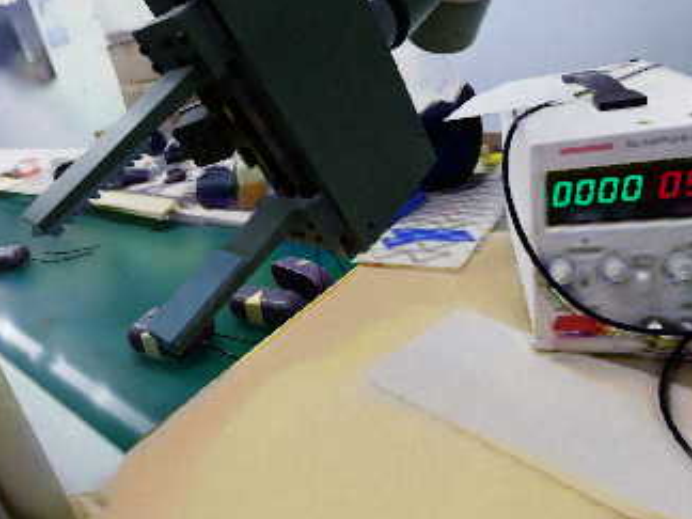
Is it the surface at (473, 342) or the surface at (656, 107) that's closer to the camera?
The surface at (656, 107).

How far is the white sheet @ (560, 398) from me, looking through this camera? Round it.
Around 36 cm.

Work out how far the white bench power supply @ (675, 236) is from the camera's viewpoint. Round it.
Around 35 cm.

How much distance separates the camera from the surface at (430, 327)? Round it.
Around 46 cm.

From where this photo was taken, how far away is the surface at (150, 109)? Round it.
Around 17 cm.

